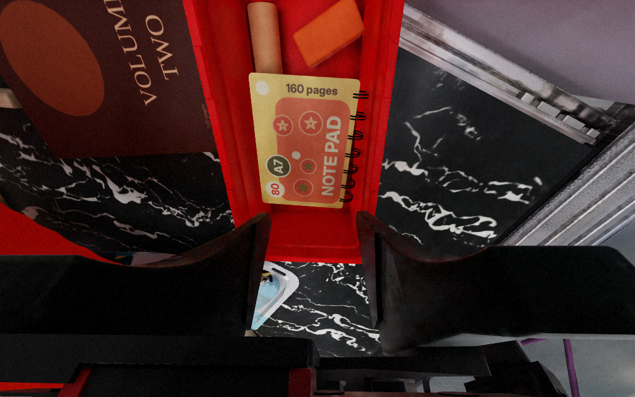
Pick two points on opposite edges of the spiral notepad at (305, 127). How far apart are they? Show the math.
Real span ≈ 10.5 cm
Opposite edges: (301, 205), (309, 75)
Span in the image = √((309 − 301)² + (205 − 75)²) = 130 px
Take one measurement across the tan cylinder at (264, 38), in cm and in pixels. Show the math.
Real span ≈ 2.0 cm
Opposite edges: (251, 39), (279, 37)
Span in the image = √((279 − 251)² + (39 − 37)²) = 28 px
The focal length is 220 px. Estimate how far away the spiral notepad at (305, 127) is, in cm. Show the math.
Distance = focal length × real span ÷ span in the image = 220 × 10.5 ÷ 130 = 17.8 cm
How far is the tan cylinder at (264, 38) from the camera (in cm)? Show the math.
Distance = focal length × real span ÷ span in the image = 220 × 2.0 ÷ 28 = 15.7 cm
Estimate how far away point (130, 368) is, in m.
0.03
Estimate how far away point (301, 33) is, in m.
0.15
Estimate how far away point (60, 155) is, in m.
0.21
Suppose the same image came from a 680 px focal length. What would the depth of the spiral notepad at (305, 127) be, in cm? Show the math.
Distance = focal length × real span ÷ span in the image = 680 × 10.5 ÷ 130 = 54.9 cm
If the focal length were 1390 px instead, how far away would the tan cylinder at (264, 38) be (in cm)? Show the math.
Distance = focal length × real span ÷ span in the image = 1390 × 2.0 ÷ 28 = 99.3 cm
